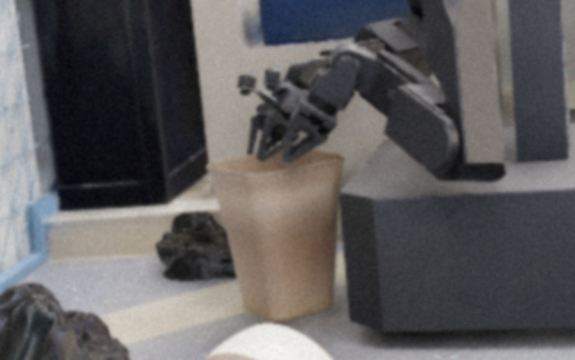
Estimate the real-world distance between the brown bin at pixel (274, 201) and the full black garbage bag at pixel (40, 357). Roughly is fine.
about 60 cm

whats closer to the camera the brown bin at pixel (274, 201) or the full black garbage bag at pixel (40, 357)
the full black garbage bag

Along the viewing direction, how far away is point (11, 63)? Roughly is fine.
about 294 cm

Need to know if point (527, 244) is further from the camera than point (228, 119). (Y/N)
N

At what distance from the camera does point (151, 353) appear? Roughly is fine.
about 224 cm

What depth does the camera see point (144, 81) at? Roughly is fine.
about 296 cm

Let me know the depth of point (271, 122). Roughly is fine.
about 243 cm

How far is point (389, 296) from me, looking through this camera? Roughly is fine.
about 211 cm

